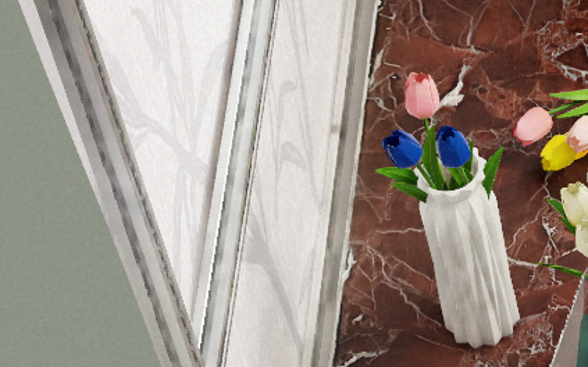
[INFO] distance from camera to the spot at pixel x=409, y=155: 3.22m
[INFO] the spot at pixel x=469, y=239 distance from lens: 3.32m
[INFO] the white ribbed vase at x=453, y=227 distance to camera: 3.31m
